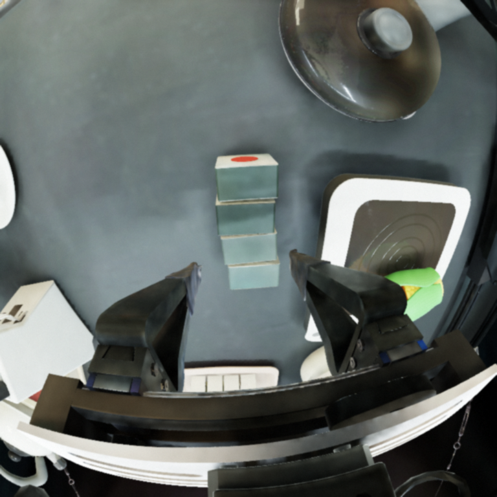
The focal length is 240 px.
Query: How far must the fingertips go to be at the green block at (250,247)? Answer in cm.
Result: About 1.3cm
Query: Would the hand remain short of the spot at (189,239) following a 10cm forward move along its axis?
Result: No
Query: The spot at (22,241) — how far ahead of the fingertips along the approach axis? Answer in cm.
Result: About 5.0cm
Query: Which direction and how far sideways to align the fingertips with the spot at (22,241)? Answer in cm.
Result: 23.0cm to the left
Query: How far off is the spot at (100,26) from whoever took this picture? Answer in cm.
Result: About 9.6cm
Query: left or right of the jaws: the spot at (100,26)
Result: Left
